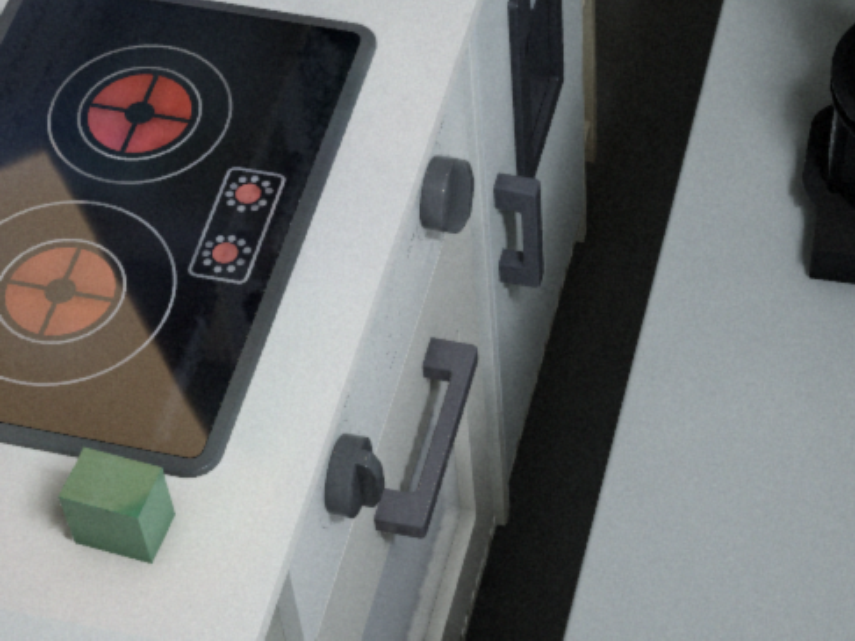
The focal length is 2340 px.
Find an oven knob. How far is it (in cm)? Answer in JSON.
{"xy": [450, 211], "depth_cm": 120.4}
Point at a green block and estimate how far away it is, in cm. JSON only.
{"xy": [120, 504], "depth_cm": 97.7}
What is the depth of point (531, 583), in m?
1.63
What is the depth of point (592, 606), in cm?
111.9
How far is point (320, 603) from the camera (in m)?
1.12
